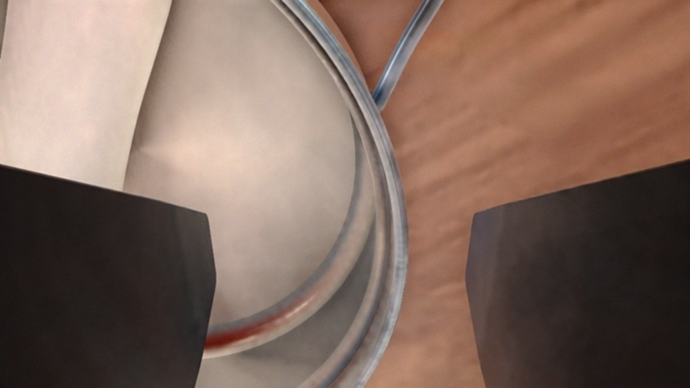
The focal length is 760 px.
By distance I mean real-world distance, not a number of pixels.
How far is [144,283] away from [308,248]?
74mm

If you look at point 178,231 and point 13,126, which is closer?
point 178,231

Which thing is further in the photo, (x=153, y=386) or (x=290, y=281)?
(x=290, y=281)

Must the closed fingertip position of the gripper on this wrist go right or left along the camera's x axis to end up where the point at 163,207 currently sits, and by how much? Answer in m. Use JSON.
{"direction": "left", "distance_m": 0.017}

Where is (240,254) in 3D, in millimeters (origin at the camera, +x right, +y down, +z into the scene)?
(-19, 11, 142)

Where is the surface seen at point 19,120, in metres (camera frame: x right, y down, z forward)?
(-0.046, -0.010, 0.107)

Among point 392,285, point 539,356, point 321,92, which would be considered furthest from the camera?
point 321,92

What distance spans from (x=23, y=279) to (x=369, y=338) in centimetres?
7.5

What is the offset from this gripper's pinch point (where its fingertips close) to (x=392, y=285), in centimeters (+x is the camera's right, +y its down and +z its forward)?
(0.7, 0.6, 0.8)

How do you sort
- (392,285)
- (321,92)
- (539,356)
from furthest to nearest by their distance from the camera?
1. (321,92)
2. (392,285)
3. (539,356)

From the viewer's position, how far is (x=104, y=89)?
0.358 ft

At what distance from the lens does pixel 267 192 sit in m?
0.136

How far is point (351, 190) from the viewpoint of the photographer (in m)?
0.133

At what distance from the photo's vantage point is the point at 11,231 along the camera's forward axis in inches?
1.67

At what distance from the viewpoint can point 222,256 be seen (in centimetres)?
14.3

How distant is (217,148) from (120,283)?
7.4 centimetres

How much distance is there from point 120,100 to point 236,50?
0.86 inches

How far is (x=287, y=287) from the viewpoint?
0.144 metres

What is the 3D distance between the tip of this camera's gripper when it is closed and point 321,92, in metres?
0.037

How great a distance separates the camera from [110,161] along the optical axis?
115mm

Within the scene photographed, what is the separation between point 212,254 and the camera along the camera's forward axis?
0.320ft

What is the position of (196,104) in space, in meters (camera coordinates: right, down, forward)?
(-0.025, -0.015, 0.130)

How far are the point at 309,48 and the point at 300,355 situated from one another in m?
0.053

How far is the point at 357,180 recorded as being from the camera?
0.433ft

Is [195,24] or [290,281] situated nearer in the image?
[195,24]

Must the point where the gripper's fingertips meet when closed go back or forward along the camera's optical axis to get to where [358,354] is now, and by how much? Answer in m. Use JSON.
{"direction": "forward", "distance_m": 0.019}
